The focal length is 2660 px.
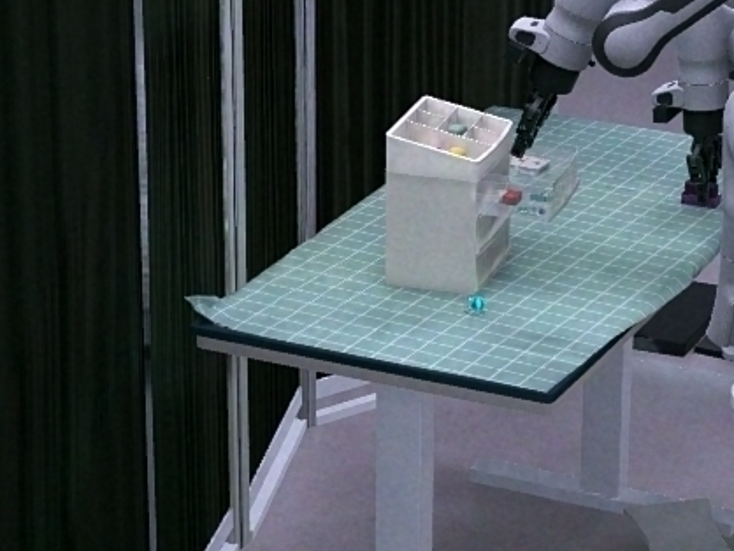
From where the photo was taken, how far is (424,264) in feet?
13.883

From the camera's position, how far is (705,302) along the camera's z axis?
599.5cm

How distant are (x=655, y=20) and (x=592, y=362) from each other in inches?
20.60

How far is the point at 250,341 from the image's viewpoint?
4078 mm

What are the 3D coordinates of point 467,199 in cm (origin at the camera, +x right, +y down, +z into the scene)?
(15.8, -12.0, 416.7)

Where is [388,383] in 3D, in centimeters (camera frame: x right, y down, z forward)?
(3.3, 16.2, 400.1)

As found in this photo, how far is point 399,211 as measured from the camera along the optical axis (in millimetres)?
4212

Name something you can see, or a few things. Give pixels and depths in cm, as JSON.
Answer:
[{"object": "white drawer organizer box", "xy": [464, 237], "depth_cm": 419.3}]

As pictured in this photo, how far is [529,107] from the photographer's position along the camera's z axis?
4092 millimetres

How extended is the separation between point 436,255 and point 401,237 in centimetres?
6.3

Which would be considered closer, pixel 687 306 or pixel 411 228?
pixel 411 228

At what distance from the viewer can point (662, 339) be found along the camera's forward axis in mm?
5799

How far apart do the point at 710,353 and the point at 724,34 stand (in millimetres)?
717

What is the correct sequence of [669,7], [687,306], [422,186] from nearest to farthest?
[669,7]
[422,186]
[687,306]

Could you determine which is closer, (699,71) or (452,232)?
(452,232)

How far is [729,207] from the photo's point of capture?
3.958 m

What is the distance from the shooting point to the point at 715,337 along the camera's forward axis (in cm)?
402.4

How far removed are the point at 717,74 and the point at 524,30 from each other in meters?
0.542
